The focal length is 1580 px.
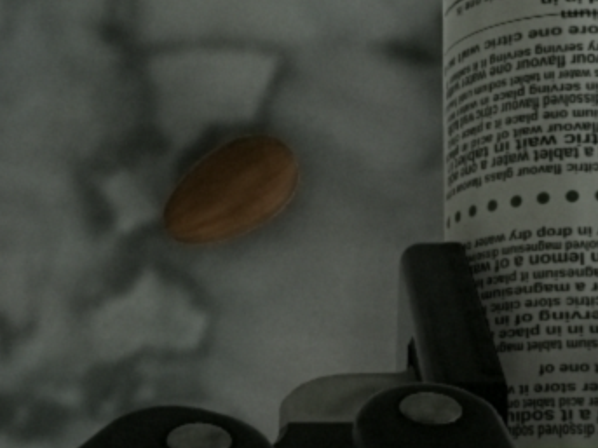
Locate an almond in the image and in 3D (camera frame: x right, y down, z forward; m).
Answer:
(244, 164), at (-0.007, -0.008, 0.215)

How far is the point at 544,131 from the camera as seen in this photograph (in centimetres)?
16.2

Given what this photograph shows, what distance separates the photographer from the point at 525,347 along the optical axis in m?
0.157

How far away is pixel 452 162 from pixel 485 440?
55mm

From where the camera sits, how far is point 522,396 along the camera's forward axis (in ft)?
0.513

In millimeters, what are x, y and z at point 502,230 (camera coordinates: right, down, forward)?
(21, 1, 162)

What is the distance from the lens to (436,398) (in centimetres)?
12.5

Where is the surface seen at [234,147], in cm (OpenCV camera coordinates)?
(-0.9, -1.1, 21.7)

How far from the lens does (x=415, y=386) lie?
0.421ft

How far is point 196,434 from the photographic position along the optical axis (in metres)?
0.118

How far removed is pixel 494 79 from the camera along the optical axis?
6.54 inches

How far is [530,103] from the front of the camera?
0.163 metres

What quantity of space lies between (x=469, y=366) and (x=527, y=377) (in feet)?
0.069
